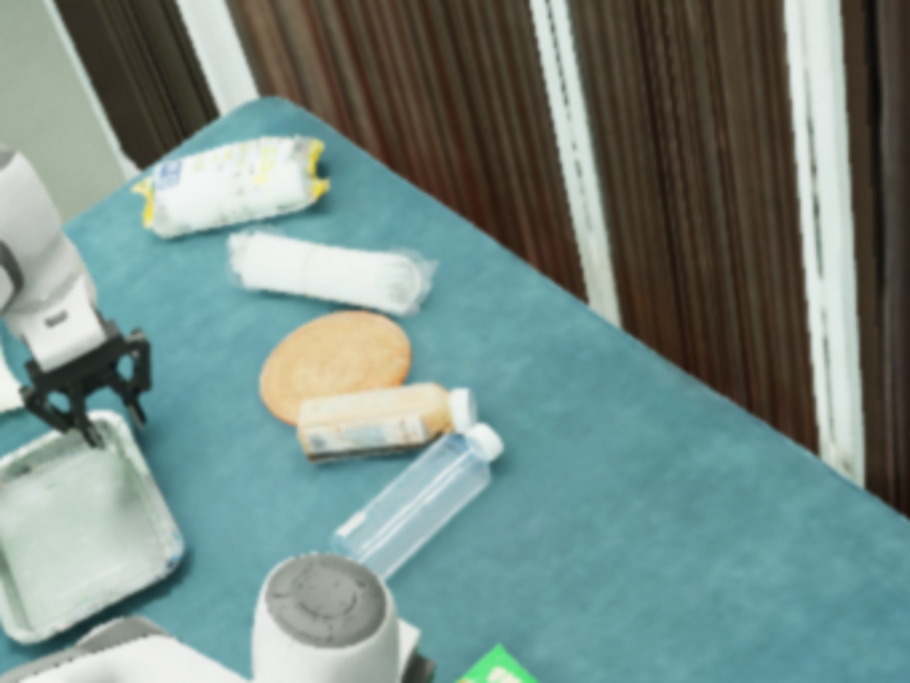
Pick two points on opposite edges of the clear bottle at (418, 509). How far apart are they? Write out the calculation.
Actual span ≈ 5.6 cm
Endpoints: (393, 481), (436, 529)
Span in the image = √((436 - 393)² + (529 - 481)²) = 64 px
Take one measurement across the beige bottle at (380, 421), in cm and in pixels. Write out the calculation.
Actual span ≈ 14.3 cm
Endpoints: (297, 433), (451, 412)
Span in the image = √((451 - 297)² + (433 - 412)²) = 155 px
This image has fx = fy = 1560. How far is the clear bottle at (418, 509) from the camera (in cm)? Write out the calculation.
Distance from the camera = focal length · actual span / span in the image = 1560 · 5.6 / 64 = 136.5 cm
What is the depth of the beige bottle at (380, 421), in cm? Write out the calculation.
Distance from the camera = focal length · actual span / span in the image = 1560 · 14.3 / 155 = 143.9 cm
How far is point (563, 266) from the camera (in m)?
1.809
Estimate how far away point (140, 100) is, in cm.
253.6
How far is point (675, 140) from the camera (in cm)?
139.5
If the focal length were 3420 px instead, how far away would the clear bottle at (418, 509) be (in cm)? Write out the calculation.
Distance from the camera = focal length · actual span / span in the image = 3420 · 5.6 / 64 = 299.2 cm
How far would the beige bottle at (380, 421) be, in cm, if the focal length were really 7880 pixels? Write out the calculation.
Distance from the camera = focal length · actual span / span in the image = 7880 · 14.3 / 155 = 727.0 cm
